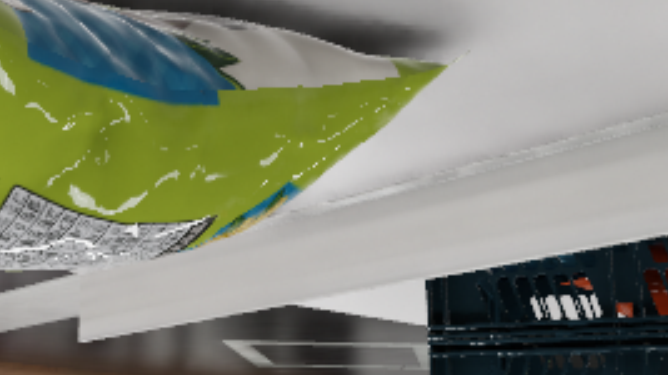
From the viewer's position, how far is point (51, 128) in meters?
0.29

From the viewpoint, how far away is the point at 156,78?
1.027 ft

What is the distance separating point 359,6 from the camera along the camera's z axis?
38.5 centimetres

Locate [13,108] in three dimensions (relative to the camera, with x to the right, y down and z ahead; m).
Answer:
(-0.073, -0.018, 0.276)

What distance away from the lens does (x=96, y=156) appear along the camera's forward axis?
0.30 meters

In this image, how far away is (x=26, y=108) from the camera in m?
0.28

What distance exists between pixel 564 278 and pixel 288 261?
0.21 metres

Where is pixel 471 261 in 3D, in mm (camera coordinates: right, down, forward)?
(59, 32, 554)

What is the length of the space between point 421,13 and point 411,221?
203mm

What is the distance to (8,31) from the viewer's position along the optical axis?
268mm

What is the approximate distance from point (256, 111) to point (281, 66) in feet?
0.06

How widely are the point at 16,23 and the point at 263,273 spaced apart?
38.7 cm

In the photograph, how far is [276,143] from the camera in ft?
1.14

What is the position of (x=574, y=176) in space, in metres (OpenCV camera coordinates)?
(0.097, -0.004, 0.525)

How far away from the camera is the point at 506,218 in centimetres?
54.5

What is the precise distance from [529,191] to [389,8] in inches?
6.86

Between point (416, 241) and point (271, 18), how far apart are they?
21.0 cm

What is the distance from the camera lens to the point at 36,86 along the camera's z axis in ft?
0.91
